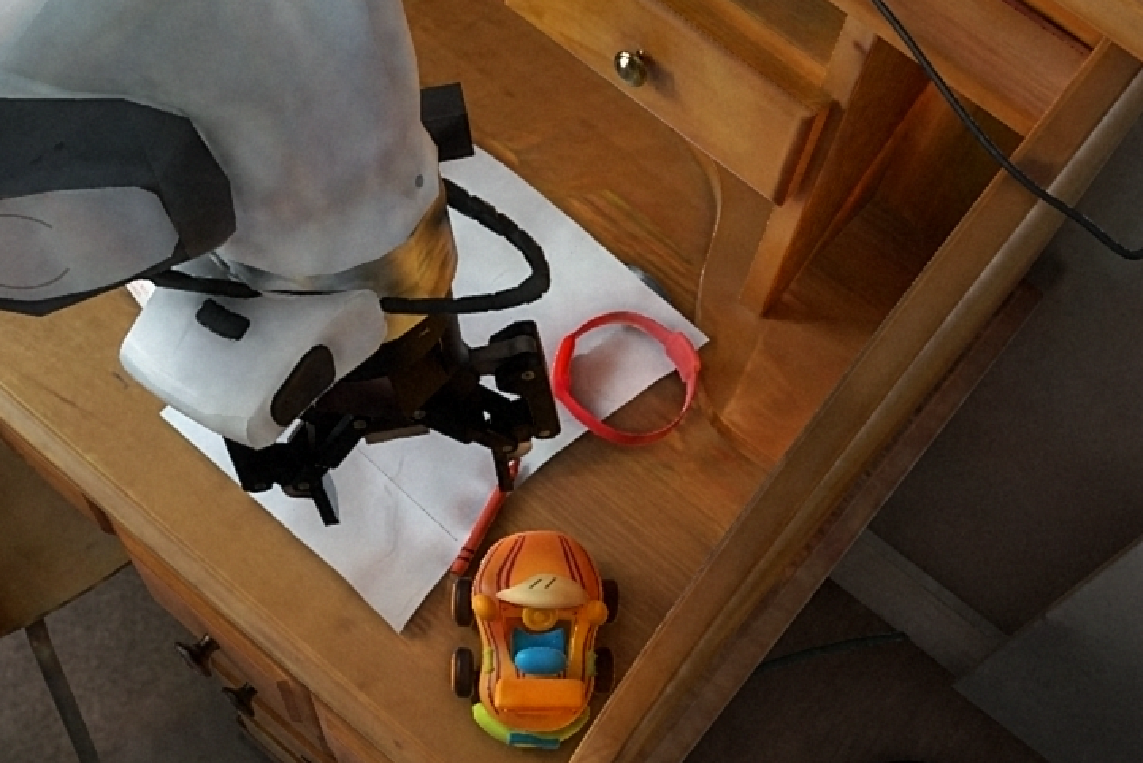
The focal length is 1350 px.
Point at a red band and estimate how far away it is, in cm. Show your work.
Position in the image: (676, 351)
Endpoints: (559, 347), (689, 406)
Apparent size = sqrt((689 - 559)^2 + (406 - 347)^2) = 143 px
Physical size ≈ 9.0 cm
Depth = focal length * physical size / apparent size = 1350 * 9.0 / 143 = 85.0 cm
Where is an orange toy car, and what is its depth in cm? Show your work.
Position in the image: (522, 628)
Endpoints: (535, 531), (535, 746)
Apparent size = 746 - 531 = 215 px
Physical size ≈ 12.1 cm
Depth = focal length * physical size / apparent size = 1350 * 12.1 / 215 = 76.0 cm
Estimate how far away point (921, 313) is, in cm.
53.3
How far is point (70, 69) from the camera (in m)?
0.38
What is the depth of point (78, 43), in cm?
37.6
